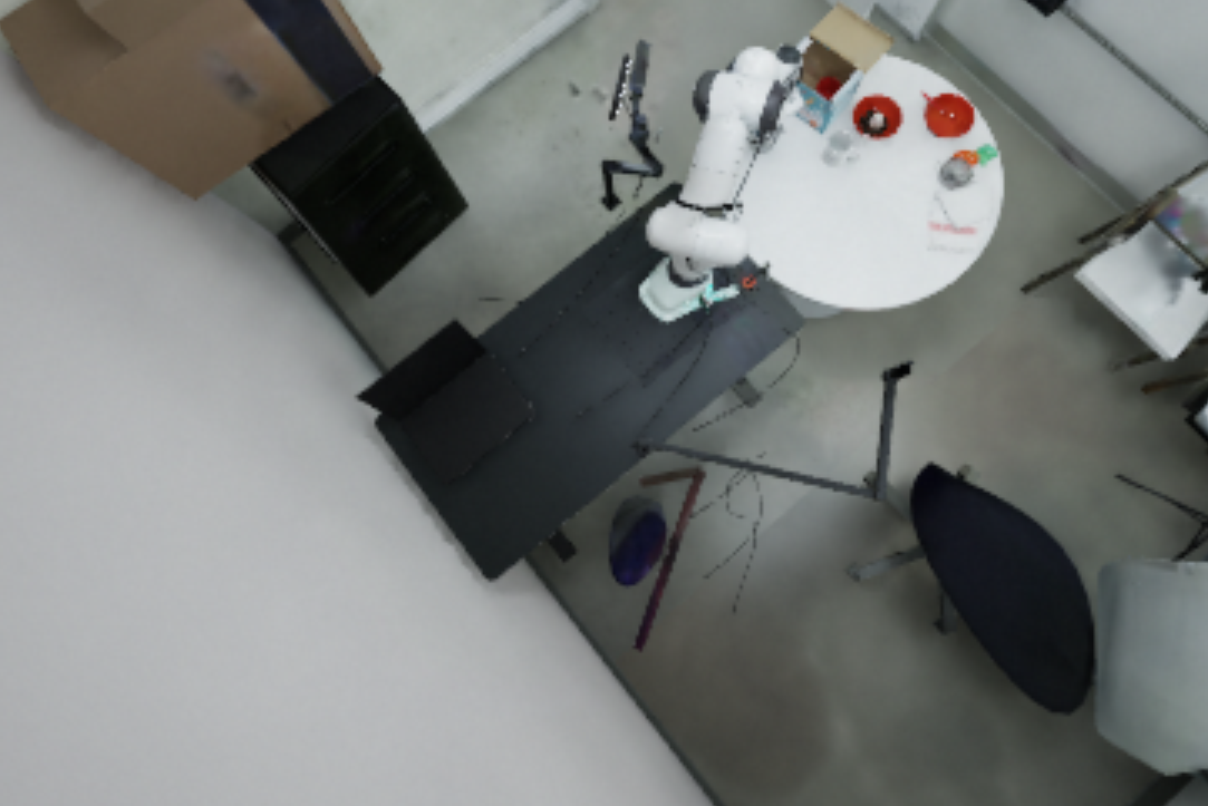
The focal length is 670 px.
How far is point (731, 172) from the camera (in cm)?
152.9
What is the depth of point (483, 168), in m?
3.125
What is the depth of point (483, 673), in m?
1.538
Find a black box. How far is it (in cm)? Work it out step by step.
Location: (369, 215)
Opposite edges: (307, 233), (422, 134)
Span in pixels = √((422 − 307)² + (233 − 134)²) = 152 px
True span ≈ 53.2 cm
Depth = focal length × true span / span in pixels = 670 × 53.2 / 152 = 234.5 cm
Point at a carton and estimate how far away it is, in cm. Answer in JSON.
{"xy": [189, 85], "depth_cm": 180.9}
